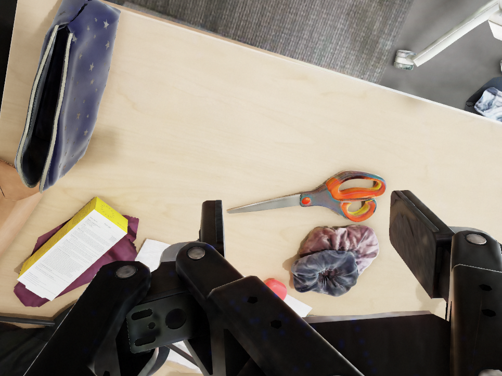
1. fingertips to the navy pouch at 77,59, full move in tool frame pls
156 millimetres left, 36 millimetres up and 229 millimetres forward
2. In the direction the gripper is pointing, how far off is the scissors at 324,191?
376 millimetres
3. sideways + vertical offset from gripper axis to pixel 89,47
151 millimetres left and 44 millimetres up
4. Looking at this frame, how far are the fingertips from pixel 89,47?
296 millimetres
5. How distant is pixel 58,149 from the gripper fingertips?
289 millimetres
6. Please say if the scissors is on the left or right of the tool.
Right
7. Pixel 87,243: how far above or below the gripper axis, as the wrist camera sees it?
189 millimetres down
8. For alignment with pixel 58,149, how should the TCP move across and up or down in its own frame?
179 millimetres left and 43 millimetres down
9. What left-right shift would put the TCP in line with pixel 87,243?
193 millimetres left
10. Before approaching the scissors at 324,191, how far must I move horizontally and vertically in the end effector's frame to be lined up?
101 millimetres right and 151 millimetres down
